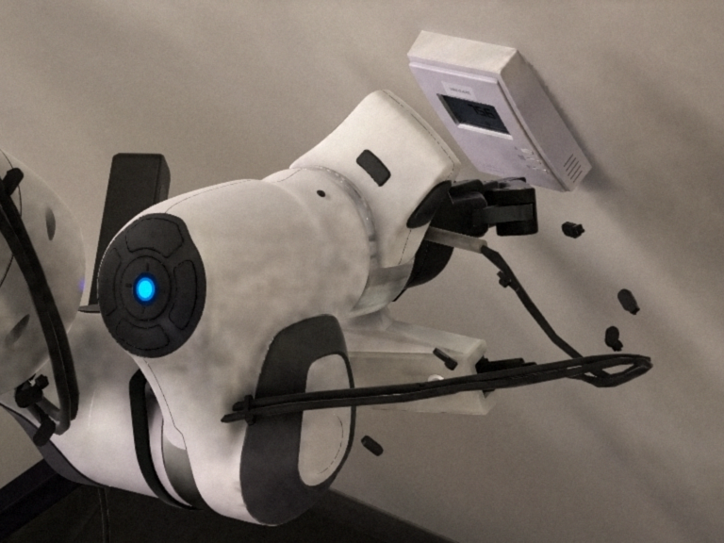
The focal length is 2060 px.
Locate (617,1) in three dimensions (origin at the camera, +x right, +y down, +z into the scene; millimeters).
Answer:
(140, -147, 1122)

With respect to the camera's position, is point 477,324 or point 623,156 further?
point 477,324

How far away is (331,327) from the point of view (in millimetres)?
1066

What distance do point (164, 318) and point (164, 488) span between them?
119 mm

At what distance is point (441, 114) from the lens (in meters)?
1.322

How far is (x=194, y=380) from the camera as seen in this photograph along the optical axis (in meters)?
1.021

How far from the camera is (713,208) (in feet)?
4.152

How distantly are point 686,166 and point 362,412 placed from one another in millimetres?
953

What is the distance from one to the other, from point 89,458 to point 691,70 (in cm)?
39.2

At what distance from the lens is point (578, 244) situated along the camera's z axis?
1.437m

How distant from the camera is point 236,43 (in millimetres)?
1500

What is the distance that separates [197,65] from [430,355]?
524 millimetres

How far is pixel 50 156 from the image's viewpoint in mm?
2034

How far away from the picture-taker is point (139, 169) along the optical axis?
50.81 inches

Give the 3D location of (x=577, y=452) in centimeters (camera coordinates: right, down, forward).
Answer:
(19.2, 16.1, 183.2)

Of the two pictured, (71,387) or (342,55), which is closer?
(71,387)

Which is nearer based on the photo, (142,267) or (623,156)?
(142,267)

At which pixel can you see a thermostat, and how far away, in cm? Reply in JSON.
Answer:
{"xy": [495, 93], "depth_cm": 125.5}
